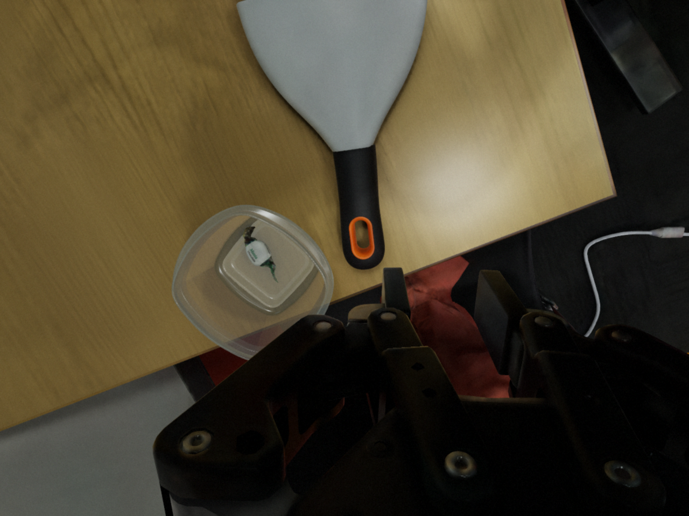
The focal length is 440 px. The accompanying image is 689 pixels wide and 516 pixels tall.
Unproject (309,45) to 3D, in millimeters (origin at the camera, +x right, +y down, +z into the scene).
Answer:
(-27, -163, 337)

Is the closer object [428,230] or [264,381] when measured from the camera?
[264,381]

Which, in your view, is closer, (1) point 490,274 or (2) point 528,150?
(1) point 490,274

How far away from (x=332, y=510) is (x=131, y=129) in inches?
15.84

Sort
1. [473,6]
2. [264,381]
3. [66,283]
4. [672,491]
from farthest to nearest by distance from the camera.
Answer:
1. [66,283]
2. [473,6]
3. [264,381]
4. [672,491]

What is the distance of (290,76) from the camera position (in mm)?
350

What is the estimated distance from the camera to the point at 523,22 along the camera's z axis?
0.349m

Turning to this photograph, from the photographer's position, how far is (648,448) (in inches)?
3.31

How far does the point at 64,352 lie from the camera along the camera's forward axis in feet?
1.516

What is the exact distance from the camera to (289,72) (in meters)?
0.348

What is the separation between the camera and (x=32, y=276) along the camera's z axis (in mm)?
439

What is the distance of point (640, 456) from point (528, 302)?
647 mm

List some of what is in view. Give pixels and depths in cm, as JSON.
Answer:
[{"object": "candy", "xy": [259, 248], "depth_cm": 39.9}]

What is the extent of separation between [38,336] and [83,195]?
0.167 m

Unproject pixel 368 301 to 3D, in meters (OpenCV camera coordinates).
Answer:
(0.041, 0.073, 0.726)

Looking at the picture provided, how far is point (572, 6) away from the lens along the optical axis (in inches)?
35.83

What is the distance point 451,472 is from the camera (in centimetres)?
6.9

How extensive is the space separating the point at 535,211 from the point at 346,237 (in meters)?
0.170
